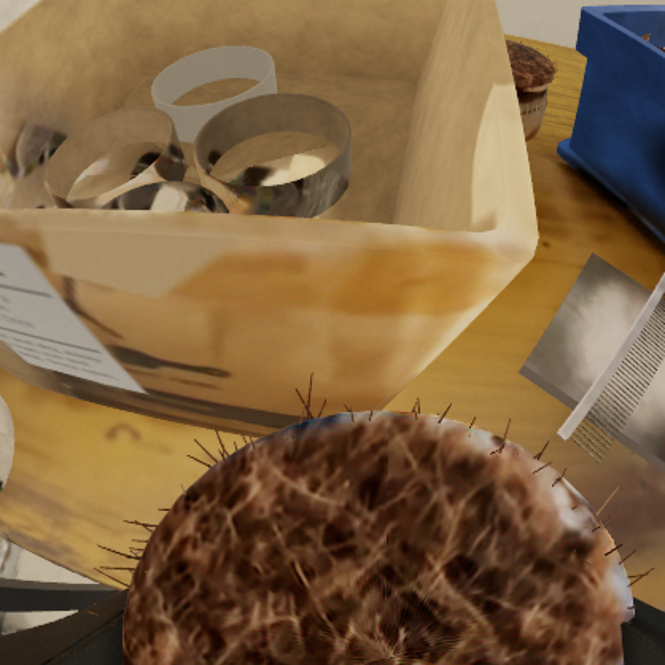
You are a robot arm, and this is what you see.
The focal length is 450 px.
**how far is it the plastic ring at (161, 129) to the surface at (398, 540)**
The vector from the plastic ring at (161, 129) to the surface at (398, 540) has a length of 10.8 in.

**how far apart the grey metal plate at (594, 295) and the surface at (579, 35)**
Straight-line distance, the grey metal plate at (594, 295) to the surface at (579, 35): 7.0 in.

**the surface at (183, 244) or the surface at (579, 35) nearer to camera**
Looking at the surface at (183, 244) and the surface at (579, 35), what sits nearer the lens is the surface at (183, 244).

**Give me the range from the camera to the plastic ring at (161, 129).**
The plastic ring at (161, 129) has a depth from the camera of 10.0 in.

**Please report the distance between the lens and the grey metal plate at (594, 295).**
The camera depth at the grey metal plate at (594, 295) is 9.6 in.

**Do you think the surface at (163, 637) or the surface at (361, 48) is closer to the camera?**
Between the surface at (163, 637) and the surface at (361, 48), the one closer to the camera is the surface at (163, 637).

